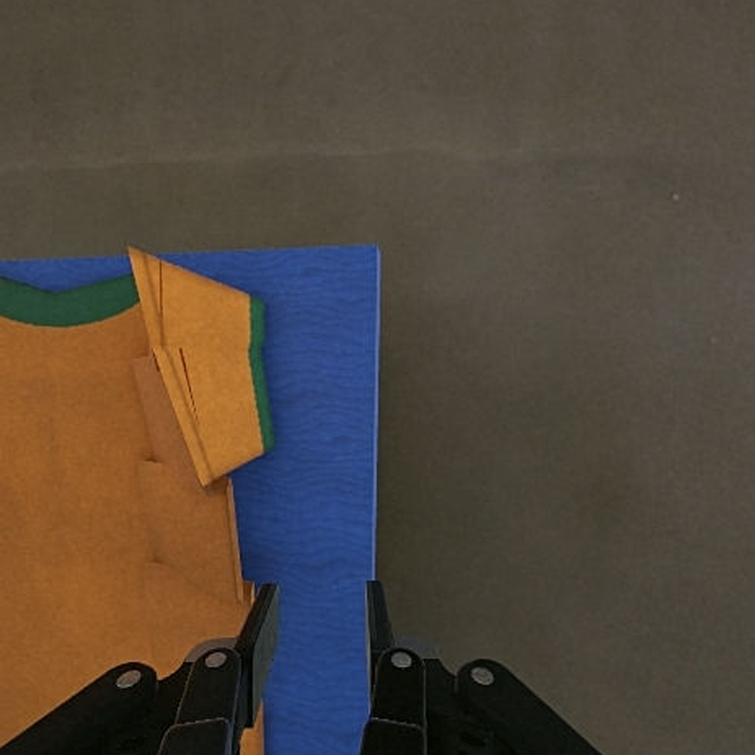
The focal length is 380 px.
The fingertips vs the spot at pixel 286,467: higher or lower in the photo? In the photo, the fingertips appear lower than the spot at pixel 286,467.
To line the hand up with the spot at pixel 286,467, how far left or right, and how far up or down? Go 3.2 cm left and 2.9 cm up.
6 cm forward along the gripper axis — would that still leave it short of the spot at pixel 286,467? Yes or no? Yes.
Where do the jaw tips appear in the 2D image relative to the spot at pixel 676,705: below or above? In the 2D image, the jaw tips are above the spot at pixel 676,705.
